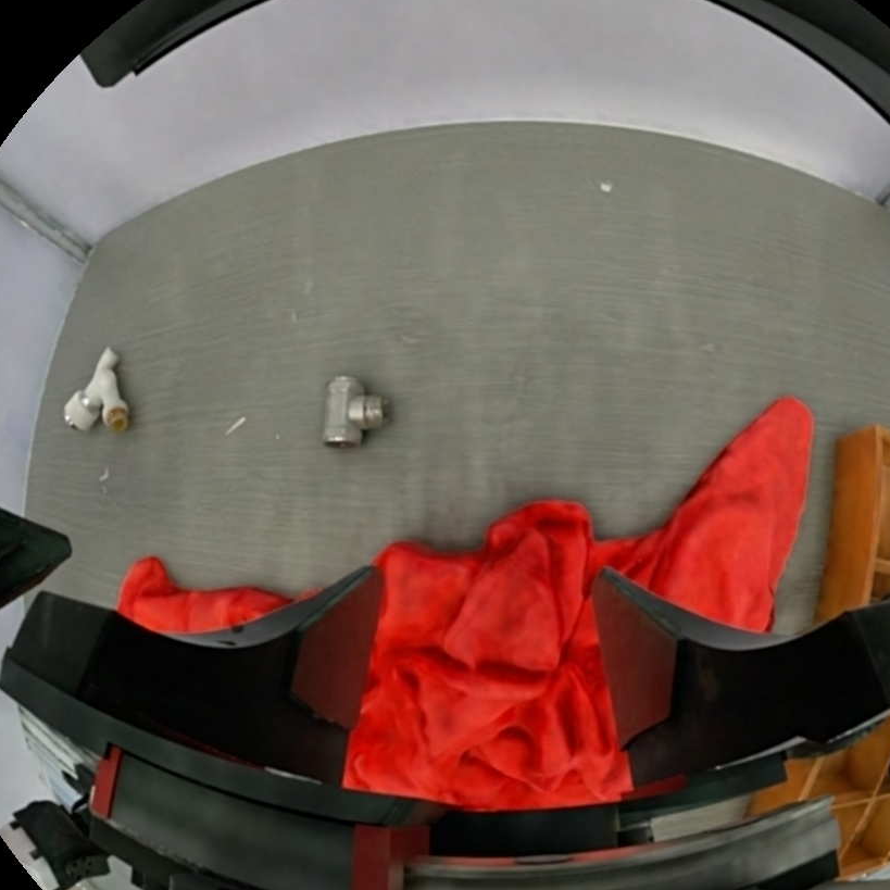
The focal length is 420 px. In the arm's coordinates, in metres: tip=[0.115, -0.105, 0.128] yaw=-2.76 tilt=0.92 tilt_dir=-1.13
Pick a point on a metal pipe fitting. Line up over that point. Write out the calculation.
Metal pipe fitting: at (340, 418)
Spot straight below the gripper: (500, 557)
Offset right in the image ~ -0.097 m
Offset up in the image ~ 0.083 m
Image right, in the arm's axes = (cos(yaw), sin(yaw)) = (cos(-2.76), sin(-2.76)) = (-0.928, -0.372)
Image up, in the arm's axes = (-sin(yaw), cos(yaw)) = (0.372, -0.928)
Move = offset right * image right + offset up * image up = -0.097 * (-0.928, -0.372) + 0.083 * (0.372, -0.928) = (0.121, -0.041) m
Target = tip + move = (0.115, -0.105) + (0.121, -0.041) = (0.236, -0.146) m
Length of the move = sqrt(0.121**2 + (-0.041)**2) = 0.128 m
Already lined up (within 0.02 m)? 0.128 >= 0.02, so no
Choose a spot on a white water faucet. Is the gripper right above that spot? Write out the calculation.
White water faucet: at (113, 413)
Spot straight below the gripper: (500, 557)
Offset right in the image ~ -0.355 m
Offset up in the image ~ 0.115 m
Image right, in the arm's axes = (cos(yaw), sin(yaw)) = (cos(-2.76), sin(-2.76)) = (-0.928, -0.372)
Image up, in the arm's axes = (-sin(yaw), cos(yaw)) = (0.372, -0.928)
Move = offset right * image right + offset up * image up = -0.355 * (-0.928, -0.372) + 0.115 * (0.372, -0.928) = (0.372, 0.025) m
Target = tip + move = (0.115, -0.105) + (0.372, 0.025) = (0.487, -0.080) m
Length of the move = sqrt(0.372**2 + 0.025**2) = 0.373 m
Lined up (within 0.02 m)? 0.373 >= 0.02, so no
